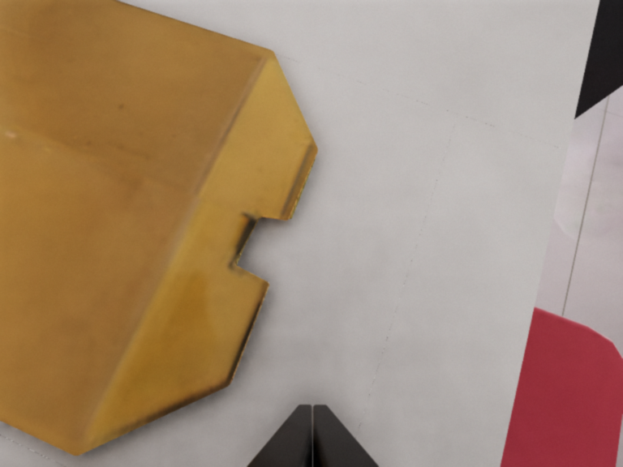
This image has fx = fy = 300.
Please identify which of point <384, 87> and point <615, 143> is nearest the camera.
point <384, 87>
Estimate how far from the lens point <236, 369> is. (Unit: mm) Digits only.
107
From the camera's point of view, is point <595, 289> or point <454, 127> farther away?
point <595, 289>
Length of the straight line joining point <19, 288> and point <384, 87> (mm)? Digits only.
170
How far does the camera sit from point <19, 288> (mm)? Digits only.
113
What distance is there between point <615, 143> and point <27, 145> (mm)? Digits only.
1373
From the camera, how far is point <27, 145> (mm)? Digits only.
127
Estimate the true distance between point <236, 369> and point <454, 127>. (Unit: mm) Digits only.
133
